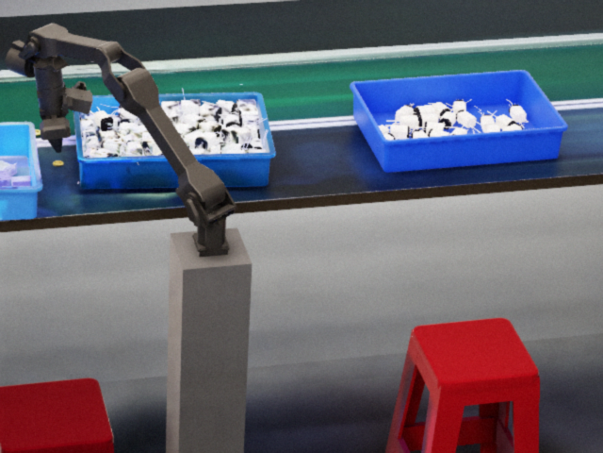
sensor-to-white electrical component near x=202, y=142 distance: 4.36 m
sensor-to-stool near x=451, y=353 distance: 4.40 m
pixel x=397, y=352 distance from viewpoint: 5.13 m
pixel x=494, y=444 behind pixel x=98, y=450 (depth): 0.66 m
